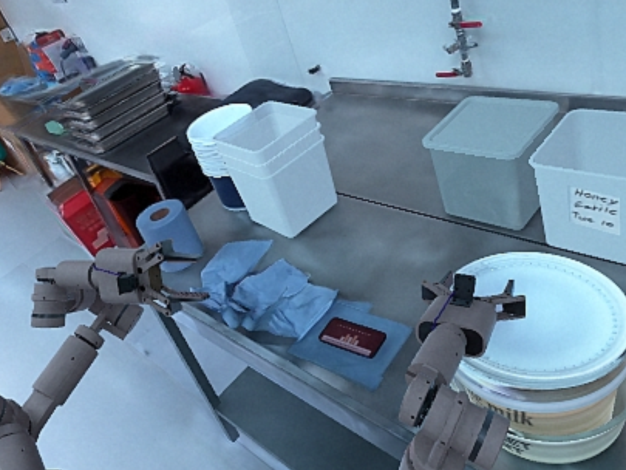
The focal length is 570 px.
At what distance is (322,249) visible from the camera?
62.15 inches

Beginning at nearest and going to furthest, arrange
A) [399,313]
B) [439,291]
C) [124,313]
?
1. [439,291]
2. [124,313]
3. [399,313]

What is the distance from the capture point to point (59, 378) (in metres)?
1.125

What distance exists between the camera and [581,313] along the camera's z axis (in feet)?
3.025

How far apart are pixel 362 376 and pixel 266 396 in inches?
40.23

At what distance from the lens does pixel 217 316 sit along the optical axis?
4.869 feet

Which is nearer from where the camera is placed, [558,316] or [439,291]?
[439,291]

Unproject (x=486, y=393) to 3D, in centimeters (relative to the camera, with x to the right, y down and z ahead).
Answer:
(25.5, 23.3, 89.4)

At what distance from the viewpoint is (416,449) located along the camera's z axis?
674mm

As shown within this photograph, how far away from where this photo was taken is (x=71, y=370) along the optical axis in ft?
3.740

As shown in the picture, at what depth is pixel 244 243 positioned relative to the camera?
1.671 metres

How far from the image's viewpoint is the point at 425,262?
1.429m

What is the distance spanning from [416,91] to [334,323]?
1.100m

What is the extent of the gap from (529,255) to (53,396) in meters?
0.931

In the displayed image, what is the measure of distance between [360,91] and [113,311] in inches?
56.57

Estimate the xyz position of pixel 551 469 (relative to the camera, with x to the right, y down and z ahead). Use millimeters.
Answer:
(377, 370, 978)

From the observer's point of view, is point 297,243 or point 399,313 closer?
point 399,313
